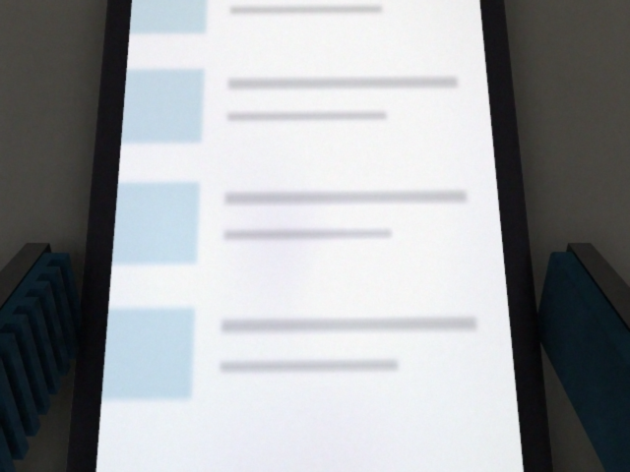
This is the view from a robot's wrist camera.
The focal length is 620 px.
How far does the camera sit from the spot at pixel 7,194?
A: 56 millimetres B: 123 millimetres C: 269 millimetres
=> B
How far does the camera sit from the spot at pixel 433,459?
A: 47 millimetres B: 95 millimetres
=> B
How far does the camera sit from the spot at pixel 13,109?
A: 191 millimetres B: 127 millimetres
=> B
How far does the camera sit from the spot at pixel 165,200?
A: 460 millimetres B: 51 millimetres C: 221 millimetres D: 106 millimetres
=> D
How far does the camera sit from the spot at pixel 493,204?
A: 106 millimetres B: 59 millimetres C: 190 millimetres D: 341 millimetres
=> A
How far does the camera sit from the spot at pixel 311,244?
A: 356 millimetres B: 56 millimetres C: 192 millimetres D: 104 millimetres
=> D
